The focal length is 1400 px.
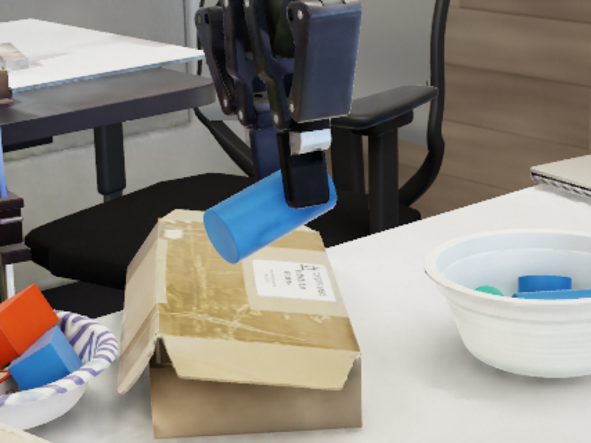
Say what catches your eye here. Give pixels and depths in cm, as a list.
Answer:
- long red block (28, 319): 86.7 cm
- brown cardboard box (206, 356): 79.1 cm
- blue cylindrical block (251, 206): 67.7 cm

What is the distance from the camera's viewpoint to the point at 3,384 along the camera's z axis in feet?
2.71

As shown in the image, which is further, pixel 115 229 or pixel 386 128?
pixel 115 229

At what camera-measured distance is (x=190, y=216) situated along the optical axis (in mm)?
1051

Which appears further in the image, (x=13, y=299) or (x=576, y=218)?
(x=576, y=218)

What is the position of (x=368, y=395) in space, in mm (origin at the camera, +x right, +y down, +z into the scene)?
(45, 107, 869)

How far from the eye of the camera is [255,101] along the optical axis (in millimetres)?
709

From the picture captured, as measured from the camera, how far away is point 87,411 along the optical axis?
85.6 centimetres

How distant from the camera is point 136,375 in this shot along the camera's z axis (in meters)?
0.78

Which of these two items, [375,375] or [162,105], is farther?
[162,105]

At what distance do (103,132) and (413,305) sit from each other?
134.1 cm

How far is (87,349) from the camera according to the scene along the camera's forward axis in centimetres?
88.2

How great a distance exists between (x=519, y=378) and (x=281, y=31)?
332 millimetres

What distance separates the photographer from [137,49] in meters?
1.20

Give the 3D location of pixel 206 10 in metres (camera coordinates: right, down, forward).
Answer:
(-0.046, -0.108, 0.722)

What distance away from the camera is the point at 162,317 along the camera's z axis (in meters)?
0.83

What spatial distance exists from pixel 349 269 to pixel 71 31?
0.39 m

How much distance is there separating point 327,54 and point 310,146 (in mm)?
51
